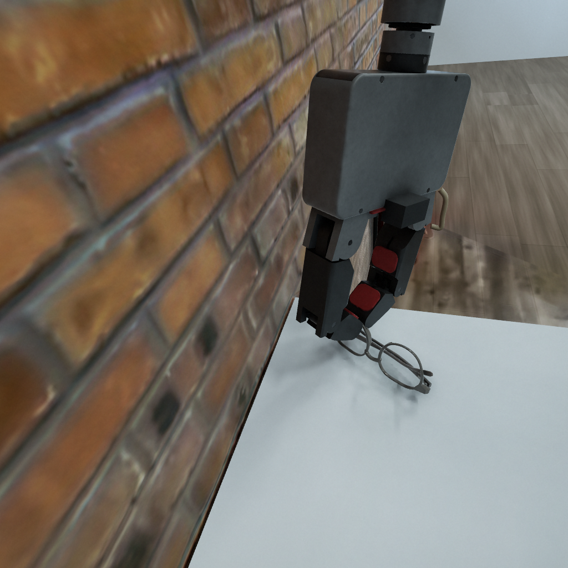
Query: Work out how far the point at (x=405, y=422) is from the camera's viewpoint.
A. 23.8 inches
B. 49.4 inches
C. 16.5 inches
D. 34.3 inches
Result: C. 16.5 inches
Query: Range to the point at (x=375, y=227)?
A. 29.9 inches
B. 63.3 inches
Result: B. 63.3 inches
Query: What's the distance to the point at (x=567, y=332) from the camera position?
A. 19.0 inches
B. 11.0 inches
Result: A. 19.0 inches
Query: Compare the point at (x=230, y=506) with the point at (x=397, y=292): which one is closer to the camera?
A. the point at (x=230, y=506)
B. the point at (x=397, y=292)
Result: A. the point at (x=230, y=506)
Query: Compute the depth of the thin frame glasses at (x=407, y=367) in camera coordinates.
A. 16.8 inches
B. 35.9 inches
Result: A. 16.8 inches
Query: Could you estimate how far the point at (x=324, y=295) is from the camera?
A. 4.2 inches
B. 15.0 inches
C. 7.9 inches
Result: B. 15.0 inches
